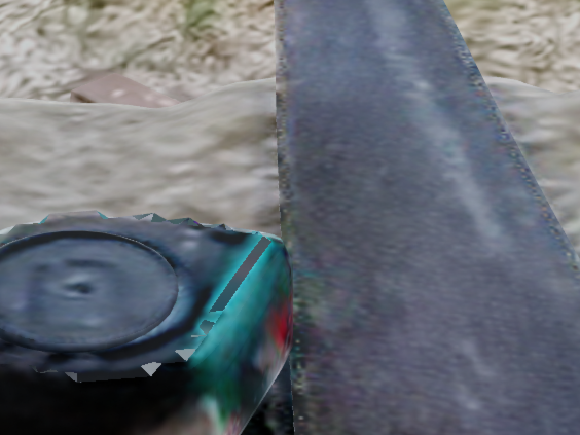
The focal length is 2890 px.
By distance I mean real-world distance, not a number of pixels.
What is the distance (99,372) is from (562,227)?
16.0 cm

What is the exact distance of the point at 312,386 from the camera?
2.194 ft

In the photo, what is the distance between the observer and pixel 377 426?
0.66 meters

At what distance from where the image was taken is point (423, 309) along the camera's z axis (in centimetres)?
69.8

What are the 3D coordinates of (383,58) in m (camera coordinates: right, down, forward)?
(0.026, -0.045, 0.811)

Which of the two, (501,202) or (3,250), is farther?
(501,202)

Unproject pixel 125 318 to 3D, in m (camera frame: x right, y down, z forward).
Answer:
(-0.036, 0.022, 0.636)

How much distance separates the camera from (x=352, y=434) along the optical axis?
2.141 feet

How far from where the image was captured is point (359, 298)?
0.70 meters

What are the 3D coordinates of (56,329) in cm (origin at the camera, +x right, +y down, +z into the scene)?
(-5.1, 2.4, 63.1)

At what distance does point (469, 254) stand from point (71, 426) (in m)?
0.14

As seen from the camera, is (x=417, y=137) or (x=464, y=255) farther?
(x=417, y=137)

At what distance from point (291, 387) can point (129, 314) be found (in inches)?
2.02

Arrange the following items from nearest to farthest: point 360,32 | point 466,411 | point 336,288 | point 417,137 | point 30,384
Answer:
point 30,384, point 466,411, point 336,288, point 417,137, point 360,32

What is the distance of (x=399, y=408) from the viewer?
66.2 cm

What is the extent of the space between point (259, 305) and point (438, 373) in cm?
4.9

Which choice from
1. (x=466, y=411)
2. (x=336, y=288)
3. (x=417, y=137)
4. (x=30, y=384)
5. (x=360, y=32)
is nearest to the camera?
(x=30, y=384)

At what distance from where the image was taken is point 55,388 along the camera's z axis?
61.9cm

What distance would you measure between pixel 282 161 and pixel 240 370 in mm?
124

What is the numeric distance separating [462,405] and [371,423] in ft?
0.07

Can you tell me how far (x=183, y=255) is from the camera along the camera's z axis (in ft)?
2.17

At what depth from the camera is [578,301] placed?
703mm

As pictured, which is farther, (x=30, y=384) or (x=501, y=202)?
(x=501, y=202)
